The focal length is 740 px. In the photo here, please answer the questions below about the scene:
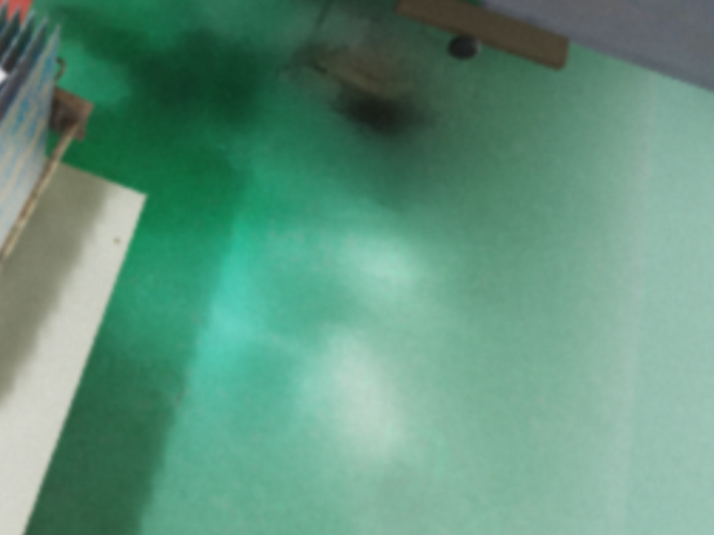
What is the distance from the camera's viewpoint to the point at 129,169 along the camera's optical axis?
1.852m

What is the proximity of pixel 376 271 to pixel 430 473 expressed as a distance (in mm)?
495

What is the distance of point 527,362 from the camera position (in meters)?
2.199

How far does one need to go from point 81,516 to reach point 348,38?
1497mm

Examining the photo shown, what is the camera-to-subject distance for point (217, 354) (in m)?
1.839

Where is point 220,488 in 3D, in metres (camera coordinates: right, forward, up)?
(-0.319, 1.765, -0.507)

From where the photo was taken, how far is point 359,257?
207.4 cm

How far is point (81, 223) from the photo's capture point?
38.06 inches

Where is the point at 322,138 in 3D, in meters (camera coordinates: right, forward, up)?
(-0.103, 2.122, 0.359)

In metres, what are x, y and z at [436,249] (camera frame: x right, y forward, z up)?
(0.174, 2.178, 0.058)

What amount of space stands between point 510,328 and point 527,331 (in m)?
0.045

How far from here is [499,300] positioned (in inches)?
87.20

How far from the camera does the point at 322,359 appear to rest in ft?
6.419

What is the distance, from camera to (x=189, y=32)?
6.658 ft

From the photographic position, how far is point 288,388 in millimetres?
1899

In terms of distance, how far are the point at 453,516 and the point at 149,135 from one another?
117.0cm
